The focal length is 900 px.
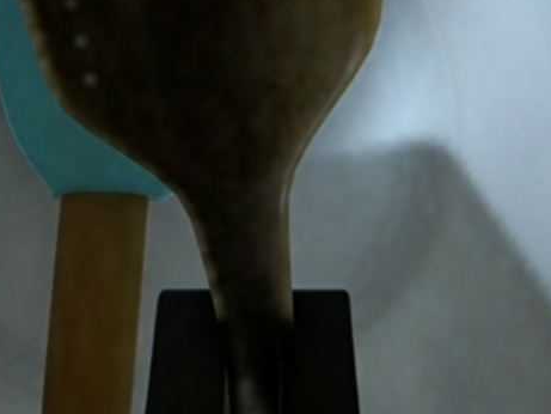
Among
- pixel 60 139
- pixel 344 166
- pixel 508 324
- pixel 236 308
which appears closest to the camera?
pixel 236 308

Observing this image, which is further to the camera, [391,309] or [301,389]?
[391,309]

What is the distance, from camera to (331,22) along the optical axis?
0.07 metres

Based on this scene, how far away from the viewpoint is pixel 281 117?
0.07 meters

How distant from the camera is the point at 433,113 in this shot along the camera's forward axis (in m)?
0.25

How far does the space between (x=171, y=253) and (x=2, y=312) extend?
0.06 m

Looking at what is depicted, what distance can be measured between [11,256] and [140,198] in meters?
0.09

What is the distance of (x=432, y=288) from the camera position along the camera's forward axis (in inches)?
9.88

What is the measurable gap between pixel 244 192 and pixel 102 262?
0.13m

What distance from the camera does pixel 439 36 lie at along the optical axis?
236mm

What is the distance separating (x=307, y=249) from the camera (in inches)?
10.48

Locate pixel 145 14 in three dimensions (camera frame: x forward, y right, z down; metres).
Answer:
(0.061, -0.009, -0.013)

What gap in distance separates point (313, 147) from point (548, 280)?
7.8 cm

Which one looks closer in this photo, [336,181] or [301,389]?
[301,389]

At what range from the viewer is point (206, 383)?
0.08 meters

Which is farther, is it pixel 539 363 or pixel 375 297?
pixel 375 297

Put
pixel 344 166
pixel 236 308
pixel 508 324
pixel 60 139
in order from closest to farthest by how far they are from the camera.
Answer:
pixel 236 308, pixel 60 139, pixel 508 324, pixel 344 166

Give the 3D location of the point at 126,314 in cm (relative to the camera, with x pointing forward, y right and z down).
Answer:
(19.1, -3.2, 2.3)

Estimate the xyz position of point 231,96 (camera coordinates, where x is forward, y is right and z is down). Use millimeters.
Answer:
(68, -3, -8)

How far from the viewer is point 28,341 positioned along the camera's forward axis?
11.08 inches

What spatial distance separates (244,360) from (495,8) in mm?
147

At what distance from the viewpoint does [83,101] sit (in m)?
0.07

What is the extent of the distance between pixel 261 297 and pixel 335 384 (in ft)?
0.04
